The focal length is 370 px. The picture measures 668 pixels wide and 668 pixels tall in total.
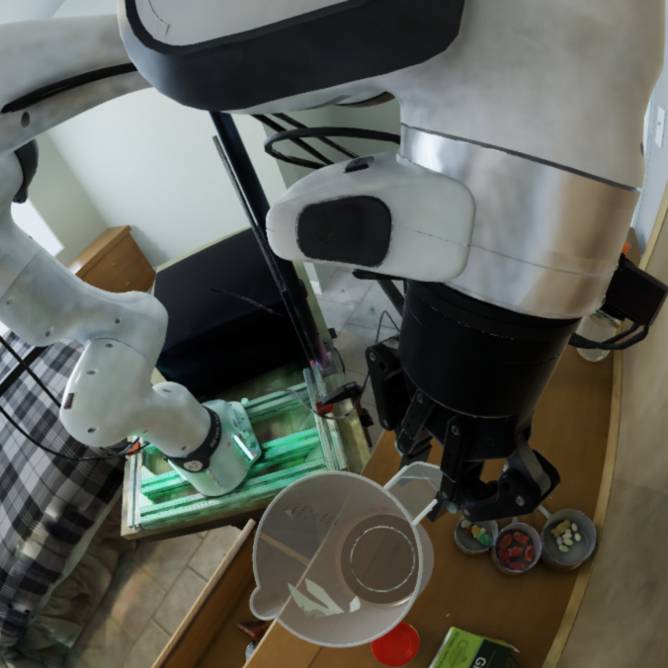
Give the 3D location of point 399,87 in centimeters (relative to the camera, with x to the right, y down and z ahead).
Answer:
(2.0, -7.3, 9.3)

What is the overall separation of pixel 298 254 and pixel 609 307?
15.7 centimetres

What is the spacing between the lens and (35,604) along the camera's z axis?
829 millimetres

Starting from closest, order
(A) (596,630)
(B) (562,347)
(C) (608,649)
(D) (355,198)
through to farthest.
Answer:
1. (D) (355,198)
2. (B) (562,347)
3. (C) (608,649)
4. (A) (596,630)

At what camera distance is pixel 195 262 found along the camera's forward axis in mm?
1045

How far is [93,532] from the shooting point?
44.80 inches

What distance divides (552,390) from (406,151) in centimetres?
63.4

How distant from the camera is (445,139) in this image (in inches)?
3.66

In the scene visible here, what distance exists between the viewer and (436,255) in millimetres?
108

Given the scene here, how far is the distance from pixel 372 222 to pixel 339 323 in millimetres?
2054

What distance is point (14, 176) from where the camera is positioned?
270 millimetres

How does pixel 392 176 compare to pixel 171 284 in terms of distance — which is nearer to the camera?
pixel 392 176

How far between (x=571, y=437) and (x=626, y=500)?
18.4 centimetres

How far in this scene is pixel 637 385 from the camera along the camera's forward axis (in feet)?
1.48

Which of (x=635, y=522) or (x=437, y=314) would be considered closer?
(x=437, y=314)

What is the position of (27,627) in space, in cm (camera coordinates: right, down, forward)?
(-124.9, 114.7, 79.1)

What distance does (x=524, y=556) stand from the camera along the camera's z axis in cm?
42.0
